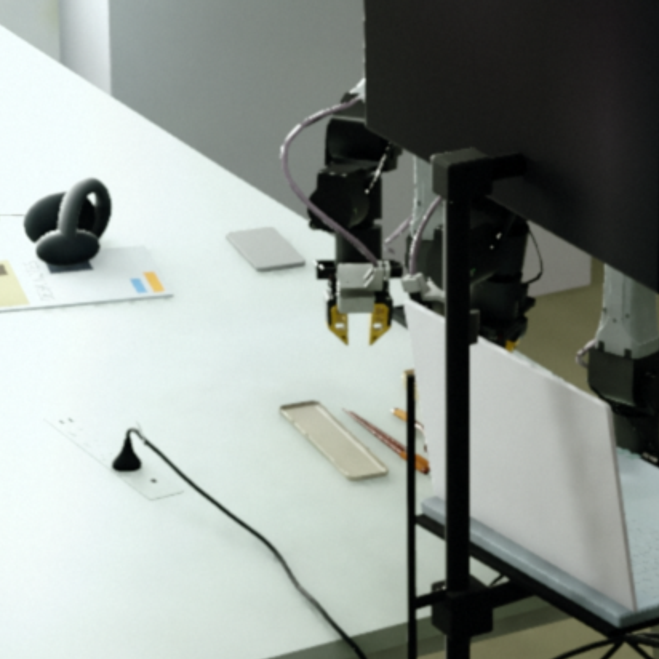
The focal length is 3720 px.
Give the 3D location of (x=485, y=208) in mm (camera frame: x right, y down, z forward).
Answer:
(171, -133, 4087)

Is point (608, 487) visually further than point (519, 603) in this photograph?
No

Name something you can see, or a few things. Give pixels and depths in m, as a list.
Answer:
- laptop stand [467, 615]: 3.838 m
- grey rectangular slab [259, 251]: 5.061 m
- printed magazine [101, 275]: 4.992 m
- black headphones [59, 232]: 5.021 m
- cutlery case lid [352, 459]: 4.420 m

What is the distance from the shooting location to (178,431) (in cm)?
451.4

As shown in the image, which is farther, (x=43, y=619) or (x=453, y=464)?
(x=43, y=619)

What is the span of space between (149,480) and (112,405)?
9.39 inches

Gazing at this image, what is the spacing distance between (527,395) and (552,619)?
1.506 feet

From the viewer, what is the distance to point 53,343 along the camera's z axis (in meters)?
4.786

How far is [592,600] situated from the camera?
378.9 centimetres

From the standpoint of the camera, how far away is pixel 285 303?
4.905 meters

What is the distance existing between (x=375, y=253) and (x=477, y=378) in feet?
1.880

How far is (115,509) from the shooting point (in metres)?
4.304

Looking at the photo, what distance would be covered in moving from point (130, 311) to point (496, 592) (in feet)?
3.747

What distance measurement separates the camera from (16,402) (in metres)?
4.605

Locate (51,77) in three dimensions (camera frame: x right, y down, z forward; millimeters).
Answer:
(-433, -393, 5818)

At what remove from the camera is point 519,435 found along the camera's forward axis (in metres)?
3.834

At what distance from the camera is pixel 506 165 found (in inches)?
145.48

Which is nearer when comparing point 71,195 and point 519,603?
point 519,603
